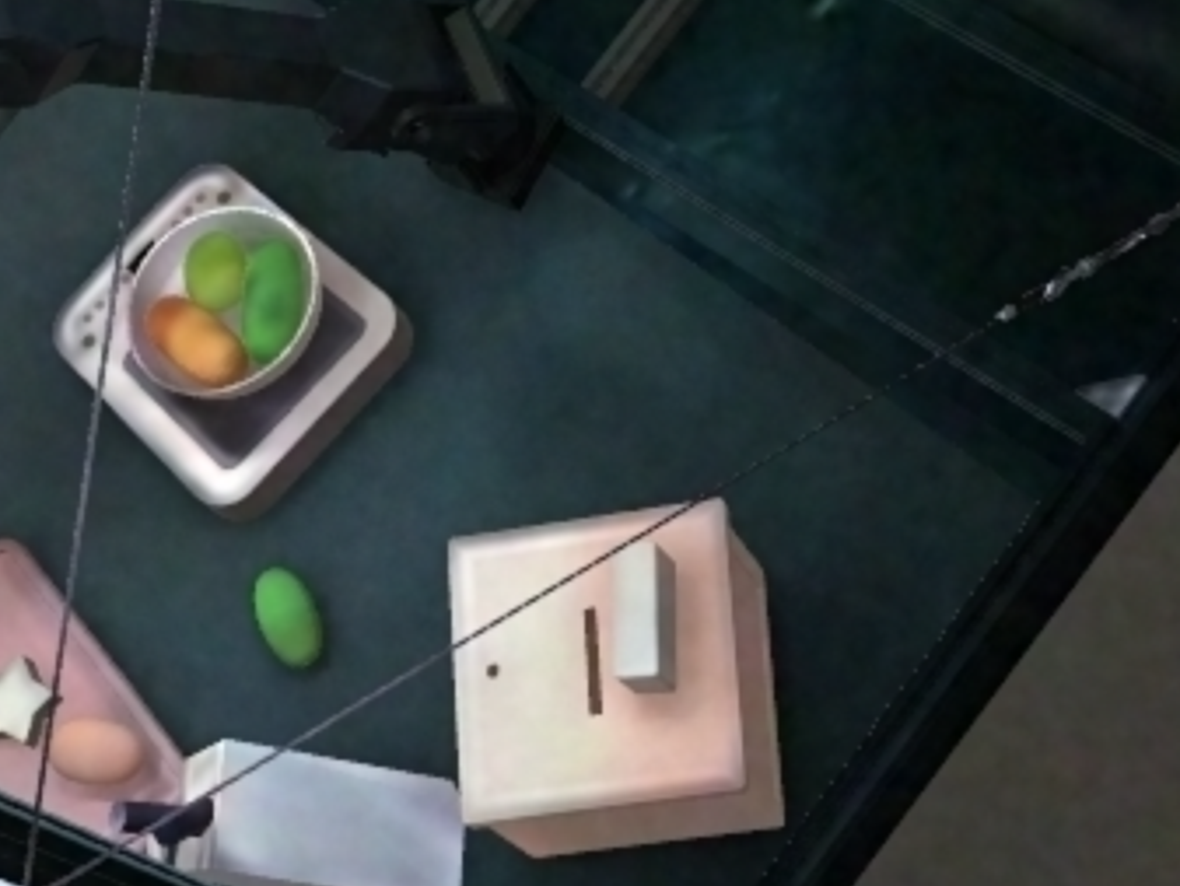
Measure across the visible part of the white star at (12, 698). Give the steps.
Actual size: about 4.9 cm
Endpoints: (6, 738), (19, 655)
Size in the image = sqrt((19 - 6)^2 + (738 - 655)^2) = 84 px
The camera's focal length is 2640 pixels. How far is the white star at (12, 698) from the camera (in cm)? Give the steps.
Depth = focal length * actual size / size in the image = 2640 * 4.9 / 84 = 154.0 cm
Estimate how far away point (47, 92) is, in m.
1.337
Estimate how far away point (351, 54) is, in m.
1.440
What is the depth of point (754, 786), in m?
1.347
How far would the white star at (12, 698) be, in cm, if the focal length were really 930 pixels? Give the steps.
Depth = focal length * actual size / size in the image = 930 * 4.9 / 84 = 54.2 cm
